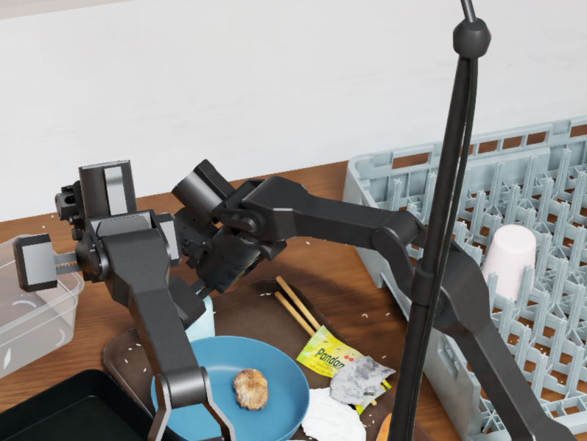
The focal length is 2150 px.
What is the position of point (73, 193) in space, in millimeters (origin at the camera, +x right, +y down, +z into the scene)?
(-245, -30, 2395)

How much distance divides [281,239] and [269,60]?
0.480 m

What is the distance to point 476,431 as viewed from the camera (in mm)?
2737

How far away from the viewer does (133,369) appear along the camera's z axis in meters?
2.801

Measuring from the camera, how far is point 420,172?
307.7 cm

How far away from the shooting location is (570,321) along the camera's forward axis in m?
2.900

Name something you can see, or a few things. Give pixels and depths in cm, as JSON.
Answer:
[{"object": "black cable", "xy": [428, 330], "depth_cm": 219.7}, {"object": "brown food scrap", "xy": [255, 396], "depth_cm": 274.6}]

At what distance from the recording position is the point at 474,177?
3103 millimetres

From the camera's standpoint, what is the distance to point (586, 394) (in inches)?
110.70

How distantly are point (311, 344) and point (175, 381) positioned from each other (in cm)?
70.7

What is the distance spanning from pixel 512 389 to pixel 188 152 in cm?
73.5

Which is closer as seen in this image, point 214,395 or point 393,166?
point 214,395

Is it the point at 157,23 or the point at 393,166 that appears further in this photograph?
the point at 393,166

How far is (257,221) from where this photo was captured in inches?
100.92

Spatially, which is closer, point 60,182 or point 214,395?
point 214,395

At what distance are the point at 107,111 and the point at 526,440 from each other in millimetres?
790

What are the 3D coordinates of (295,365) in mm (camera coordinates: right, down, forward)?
(3, 186, 2758)

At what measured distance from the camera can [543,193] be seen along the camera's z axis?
303.5cm
